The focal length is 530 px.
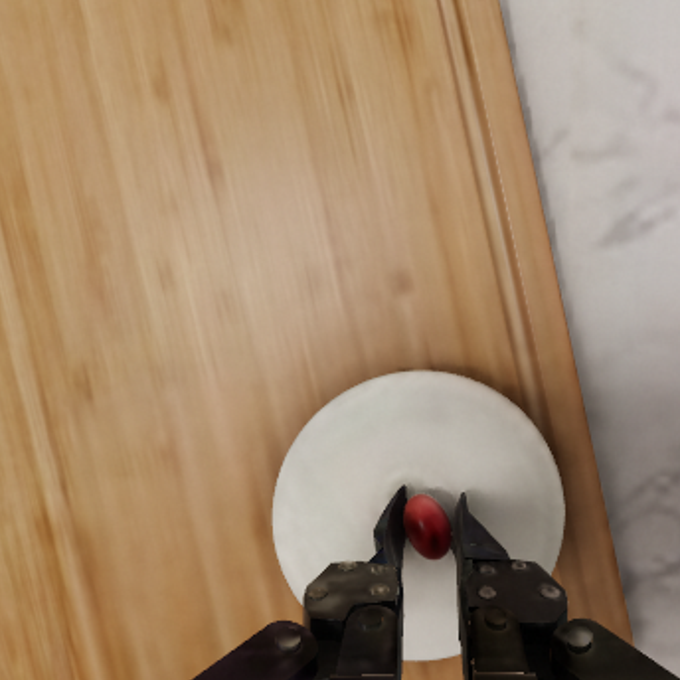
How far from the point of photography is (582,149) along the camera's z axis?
215mm

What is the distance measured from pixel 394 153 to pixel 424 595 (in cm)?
17.6

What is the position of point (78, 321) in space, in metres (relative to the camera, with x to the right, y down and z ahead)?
(-0.105, -0.011, 0.246)

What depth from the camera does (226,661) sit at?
0.406 feet

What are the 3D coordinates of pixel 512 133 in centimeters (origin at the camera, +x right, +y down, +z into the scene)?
(7.2, -8.6, 20.1)

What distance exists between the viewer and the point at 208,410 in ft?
0.793

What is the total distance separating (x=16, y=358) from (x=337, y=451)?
14.3cm

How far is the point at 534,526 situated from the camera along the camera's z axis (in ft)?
0.667

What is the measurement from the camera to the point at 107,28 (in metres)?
0.225

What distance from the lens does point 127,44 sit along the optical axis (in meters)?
0.225

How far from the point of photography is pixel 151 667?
0.862 feet

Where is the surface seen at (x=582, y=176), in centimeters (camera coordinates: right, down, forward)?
(11.0, -7.5, 21.7)

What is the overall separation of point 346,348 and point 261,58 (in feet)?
0.410

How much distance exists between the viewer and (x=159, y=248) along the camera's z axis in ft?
0.771

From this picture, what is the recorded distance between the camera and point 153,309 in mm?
239
